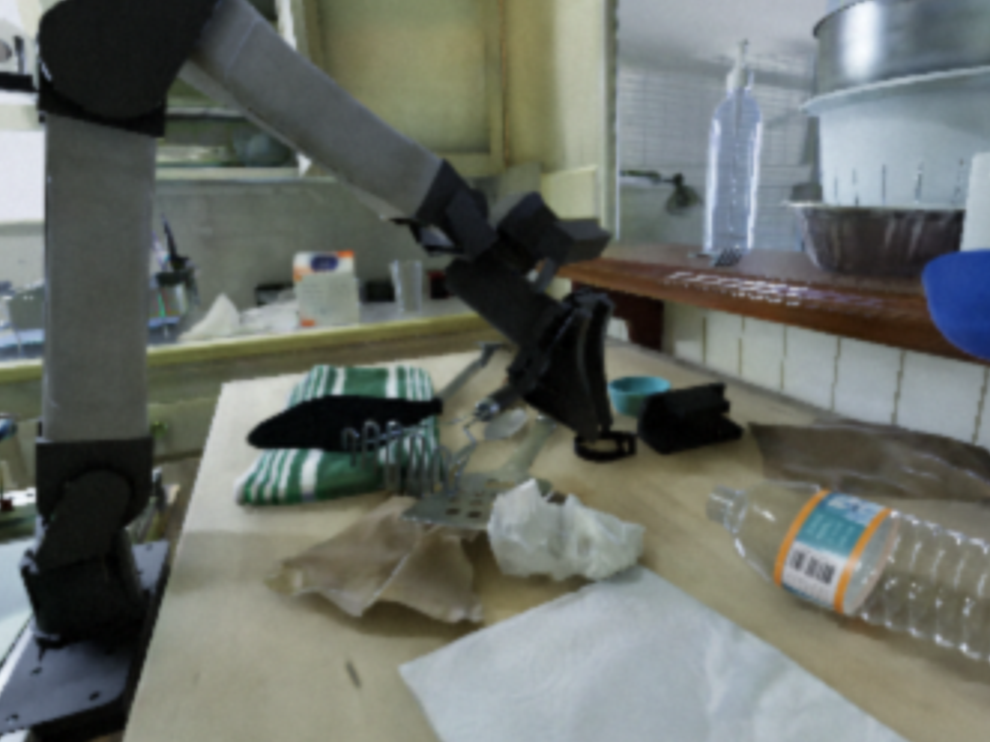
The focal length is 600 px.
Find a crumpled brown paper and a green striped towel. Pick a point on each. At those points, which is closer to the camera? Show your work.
Crumpled brown paper: pixel (363, 575), depth ≈ 38.3 cm
Green striped towel: pixel (315, 480), depth ≈ 49.9 cm
Depths: 38.3 < 49.9
Closer to the camera: crumpled brown paper
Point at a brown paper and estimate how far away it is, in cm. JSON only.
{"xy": [904, 453], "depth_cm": 53.3}
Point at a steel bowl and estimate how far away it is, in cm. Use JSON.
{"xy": [931, 16], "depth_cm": 47.9}
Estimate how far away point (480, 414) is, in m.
0.655
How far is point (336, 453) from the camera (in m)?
0.559
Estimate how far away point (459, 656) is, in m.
0.318
